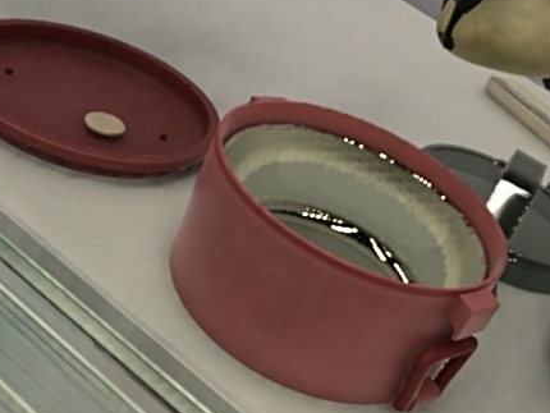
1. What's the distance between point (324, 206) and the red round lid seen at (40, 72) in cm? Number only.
18.0
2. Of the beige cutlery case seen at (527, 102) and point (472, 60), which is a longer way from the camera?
beige cutlery case seen at (527, 102)
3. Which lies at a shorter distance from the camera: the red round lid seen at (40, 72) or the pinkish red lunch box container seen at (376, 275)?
pinkish red lunch box container
